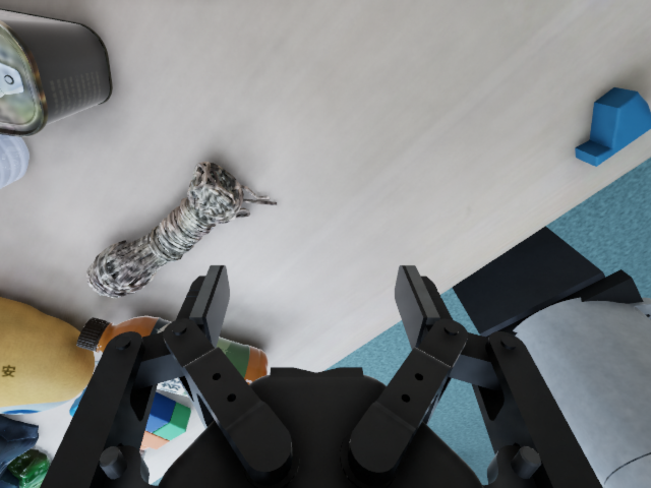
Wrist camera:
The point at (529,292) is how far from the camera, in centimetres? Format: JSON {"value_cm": 40.2}
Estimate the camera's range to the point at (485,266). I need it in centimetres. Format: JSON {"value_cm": 46.5}
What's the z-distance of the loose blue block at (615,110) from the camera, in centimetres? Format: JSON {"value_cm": 24.6}
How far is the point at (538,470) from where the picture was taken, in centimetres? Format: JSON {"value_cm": 8.9}
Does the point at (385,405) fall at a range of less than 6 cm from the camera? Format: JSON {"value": false}
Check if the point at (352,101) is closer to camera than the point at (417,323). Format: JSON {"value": false}
